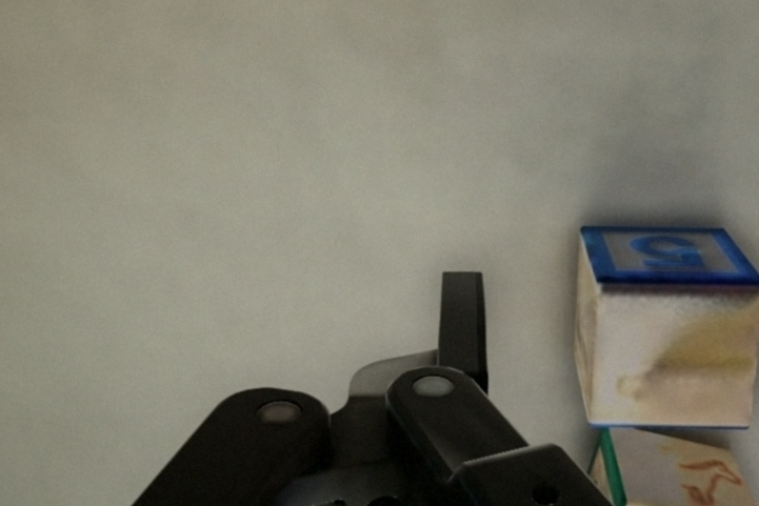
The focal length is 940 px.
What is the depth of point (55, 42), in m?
0.175
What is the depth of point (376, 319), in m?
0.190
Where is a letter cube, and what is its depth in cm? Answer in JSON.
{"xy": [633, 363], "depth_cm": 16.1}
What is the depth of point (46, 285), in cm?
18.9
